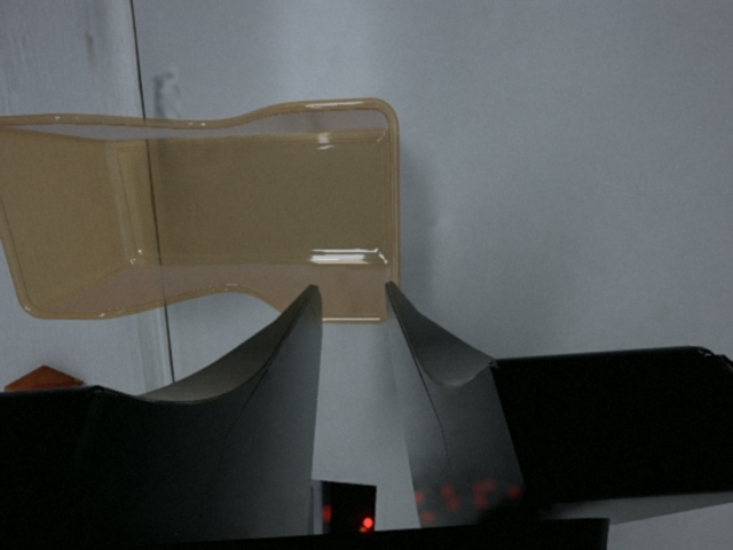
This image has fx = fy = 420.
the spot at (553,306) horizontal side vs hand	right
lateral correction for the spot at (452,218)	right
the spot at (553,306) offset from fingertips along pointing direction	2.7 centimetres
